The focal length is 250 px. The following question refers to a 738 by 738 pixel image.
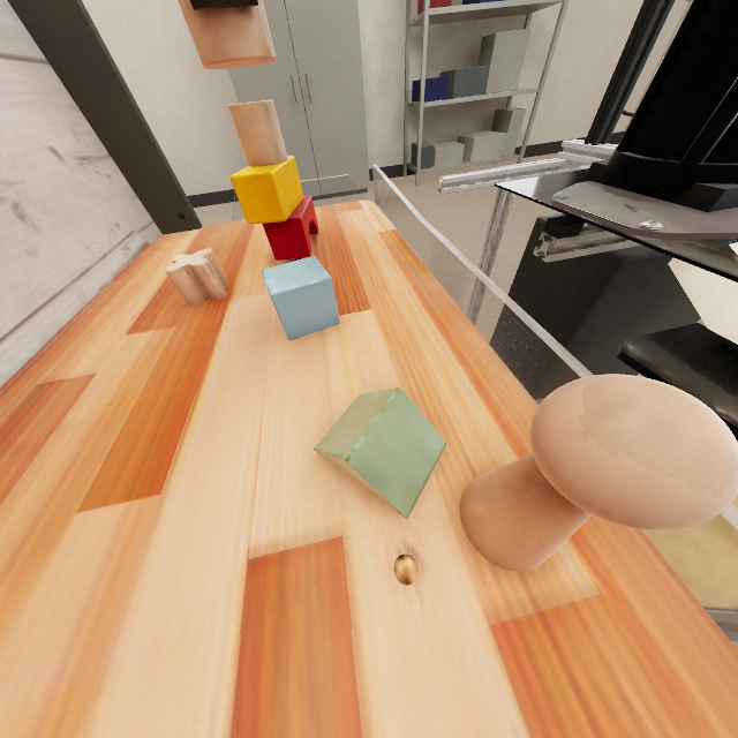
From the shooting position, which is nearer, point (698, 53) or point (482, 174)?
point (698, 53)

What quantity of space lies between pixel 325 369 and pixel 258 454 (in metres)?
0.046

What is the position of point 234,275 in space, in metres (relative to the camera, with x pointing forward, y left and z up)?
(0.194, 0.105, 0.074)

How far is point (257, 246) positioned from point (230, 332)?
0.419ft

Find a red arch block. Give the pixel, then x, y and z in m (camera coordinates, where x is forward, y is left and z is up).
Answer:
(283, 238), at (0.190, 0.066, 0.101)

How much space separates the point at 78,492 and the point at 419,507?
0.394 feet

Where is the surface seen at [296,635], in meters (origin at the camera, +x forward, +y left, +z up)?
(0.060, 0.018, -0.065)

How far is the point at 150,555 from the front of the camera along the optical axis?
0.243 ft

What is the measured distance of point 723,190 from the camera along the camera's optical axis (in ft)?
0.420

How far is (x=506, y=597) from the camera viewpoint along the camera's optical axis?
6.2cm

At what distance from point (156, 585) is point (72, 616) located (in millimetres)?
21

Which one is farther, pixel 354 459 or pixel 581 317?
pixel 581 317

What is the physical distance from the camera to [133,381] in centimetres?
12.4

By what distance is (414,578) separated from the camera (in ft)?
0.215

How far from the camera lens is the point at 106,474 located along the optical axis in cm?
9.2

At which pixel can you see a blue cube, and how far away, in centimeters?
[292,293], 11.7 centimeters

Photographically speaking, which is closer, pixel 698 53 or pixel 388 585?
pixel 388 585

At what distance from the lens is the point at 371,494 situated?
80 mm

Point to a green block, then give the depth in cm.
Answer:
(366,435), 7.3 cm

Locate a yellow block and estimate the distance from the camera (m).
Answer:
(256,186), 0.161 m

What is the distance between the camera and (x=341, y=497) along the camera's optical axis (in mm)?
80

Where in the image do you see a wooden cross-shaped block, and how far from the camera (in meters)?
(197,284), 0.163 meters
